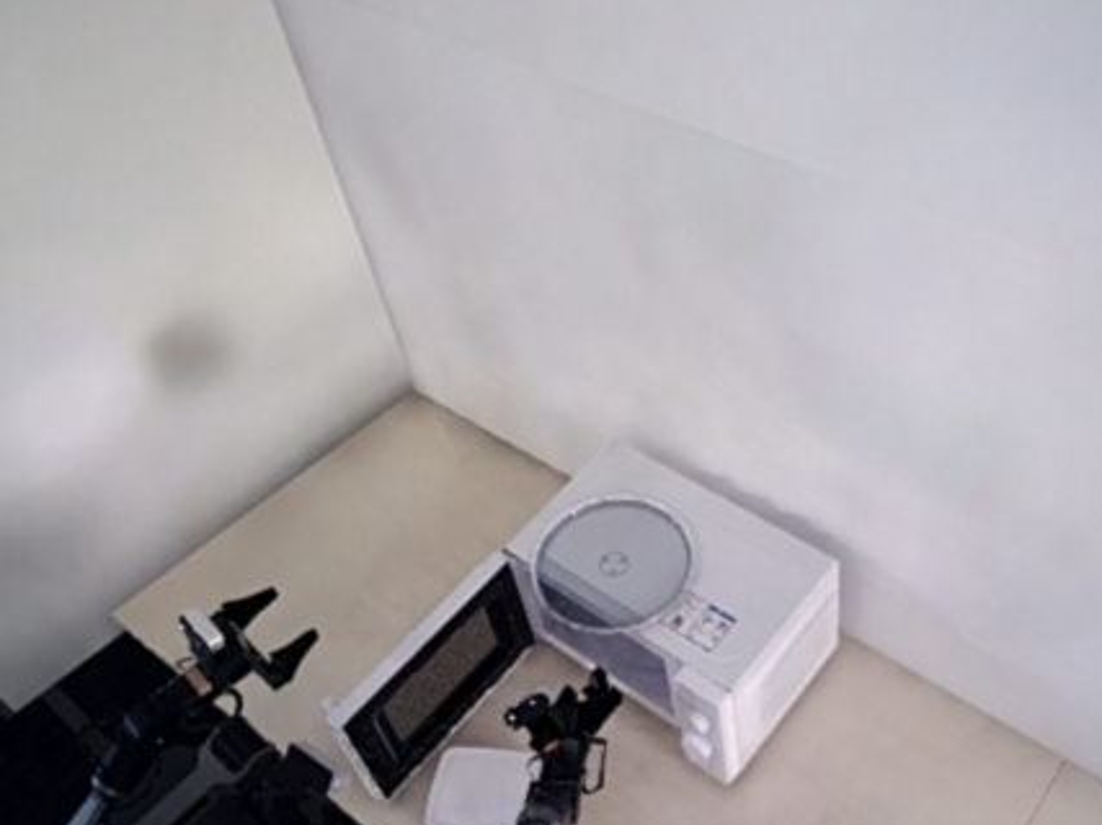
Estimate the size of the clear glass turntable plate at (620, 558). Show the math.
True size ≈ 24.3 cm
Edges: (531, 563), (694, 563)
Apparent size = 694 − 531 = 163 px
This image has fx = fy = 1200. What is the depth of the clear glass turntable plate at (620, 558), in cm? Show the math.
Distance = focal length × true size ÷ apparent size = 1200 × 24.3 ÷ 163 = 178.9 cm
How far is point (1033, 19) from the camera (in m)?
1.036
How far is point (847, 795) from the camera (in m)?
1.777
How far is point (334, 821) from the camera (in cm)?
180.4
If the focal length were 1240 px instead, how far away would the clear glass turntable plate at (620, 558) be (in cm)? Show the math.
Distance = focal length × true size ÷ apparent size = 1240 × 24.3 ÷ 163 = 184.9 cm
